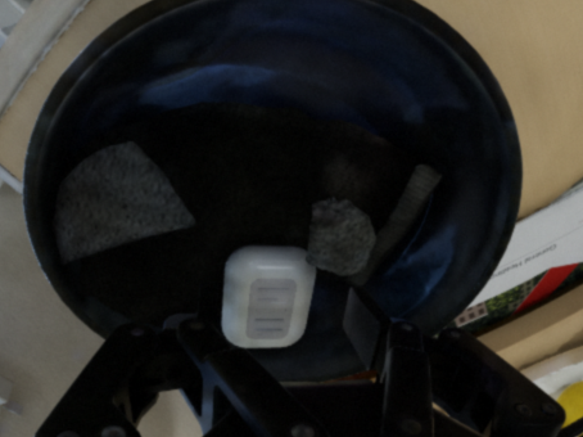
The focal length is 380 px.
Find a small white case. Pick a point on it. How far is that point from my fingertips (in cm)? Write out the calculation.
Where the fingertips would meet: at (280, 299), depth ≈ 17.2 cm
Small white case: at (276, 284), depth ≈ 17.3 cm
Ahead = object depth − fingertip depth = 17.3 − 17.2 = 0.1 cm
Right of the fingertips ≈ -0.2 cm
Down from the fingertips ≈ -0.7 cm
Distance = √(ahead² + right² + down²) = √(0.1² + (-0.2)² + (-0.7)²) = 0.7 cm
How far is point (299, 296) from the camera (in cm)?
17.7
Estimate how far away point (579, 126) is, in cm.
14.1
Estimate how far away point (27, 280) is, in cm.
30.2
